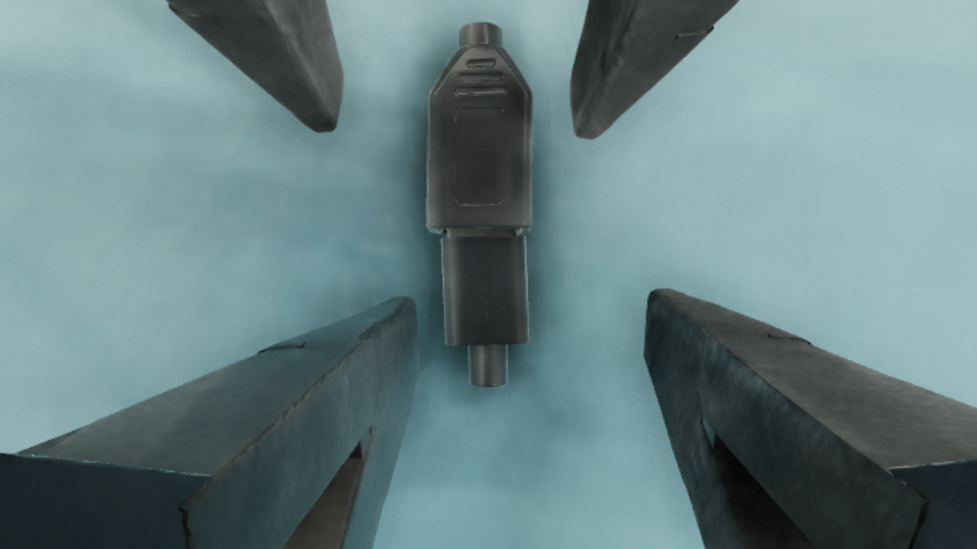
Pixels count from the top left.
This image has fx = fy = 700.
Lateral offset, tool tip to the point at 726,231 (metres)? Roughly is fine.
Right 0.04 m.
TCP to the usb plug, side/vertical/depth components (metres)? Roughly is fine.
Left 0.01 m; up 0.01 m; forward 0.02 m.
Check whether the end effector's approach axis comes within 0.04 m of the point at 525,213. (yes/no)
Yes.
How far ahead of your fingertips is the point at 726,231, counting only the way the gripper faces (metres)? Roughly is fine.
0.03 m.
Ignoring left-right and up-down, how far ahead of the fingers along the approach axis is the point at 525,213 (metres)? Roughly is fine.
0.02 m.
